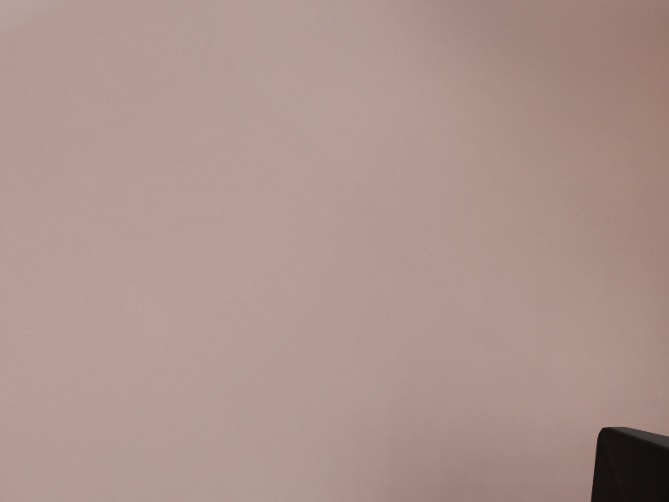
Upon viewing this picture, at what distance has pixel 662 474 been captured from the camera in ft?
0.23

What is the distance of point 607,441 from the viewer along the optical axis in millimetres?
82

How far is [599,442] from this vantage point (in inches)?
3.32

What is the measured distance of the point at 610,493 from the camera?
0.266 ft

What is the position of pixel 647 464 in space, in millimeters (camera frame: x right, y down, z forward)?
(27, 19, 72)

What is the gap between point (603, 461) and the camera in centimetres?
8.3

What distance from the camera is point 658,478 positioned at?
0.07 meters

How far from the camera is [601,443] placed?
84 mm

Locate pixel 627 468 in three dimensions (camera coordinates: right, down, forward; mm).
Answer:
(27, 20, 77)

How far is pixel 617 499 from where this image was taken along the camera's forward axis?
0.08m

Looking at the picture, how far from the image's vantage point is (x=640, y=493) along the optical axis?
74mm

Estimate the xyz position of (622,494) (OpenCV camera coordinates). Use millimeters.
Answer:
(27, 23, 78)
